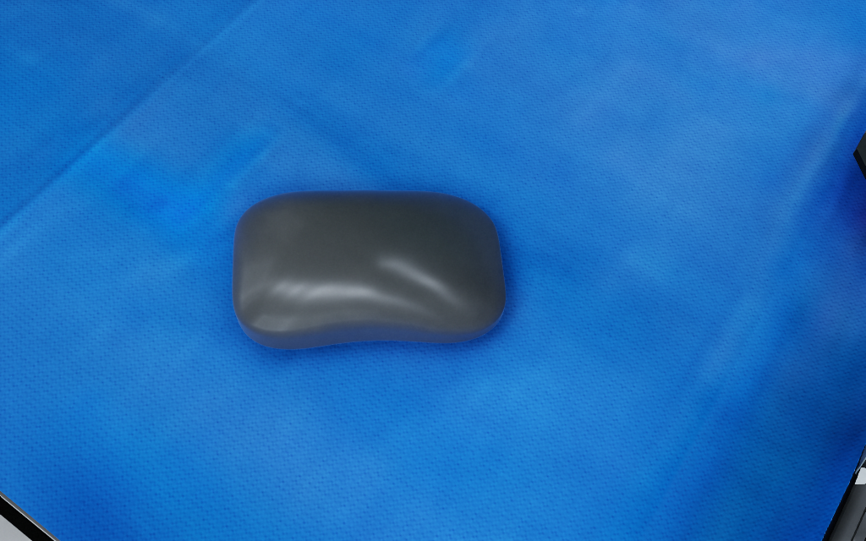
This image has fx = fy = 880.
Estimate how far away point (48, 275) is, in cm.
35.4
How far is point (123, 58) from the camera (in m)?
0.410
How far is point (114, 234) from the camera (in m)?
0.364
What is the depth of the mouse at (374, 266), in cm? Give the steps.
Actual span ≈ 10.3 cm
Opposite edges: (232, 272), (502, 261)
Span in the image = sqrt((502 - 232)^2 + (272 - 261)^2) = 270 px
Distance from the camera = focal length * actual span / span in the image = 880 * 10.3 / 270 = 33.6 cm
